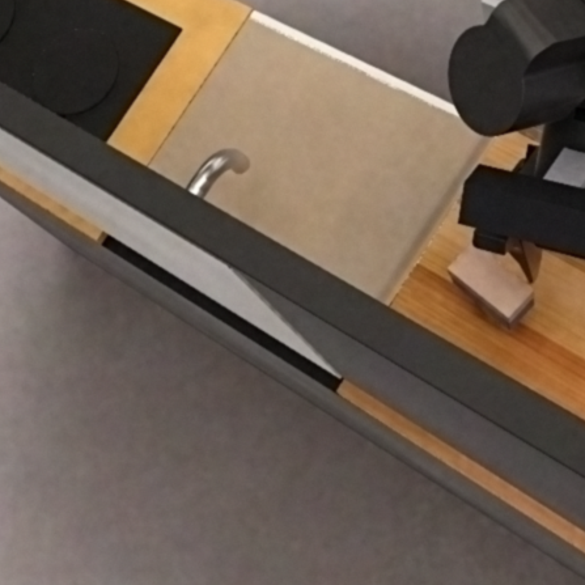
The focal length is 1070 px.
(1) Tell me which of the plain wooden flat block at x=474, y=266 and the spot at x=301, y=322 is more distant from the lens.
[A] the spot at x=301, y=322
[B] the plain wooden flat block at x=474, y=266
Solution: [B] the plain wooden flat block at x=474, y=266
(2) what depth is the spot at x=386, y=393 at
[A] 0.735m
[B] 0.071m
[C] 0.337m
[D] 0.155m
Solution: [A] 0.735m
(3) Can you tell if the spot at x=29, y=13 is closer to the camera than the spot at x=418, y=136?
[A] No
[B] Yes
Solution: [A] No
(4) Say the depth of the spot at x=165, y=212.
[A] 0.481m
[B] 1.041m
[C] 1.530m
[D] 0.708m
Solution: [A] 0.481m
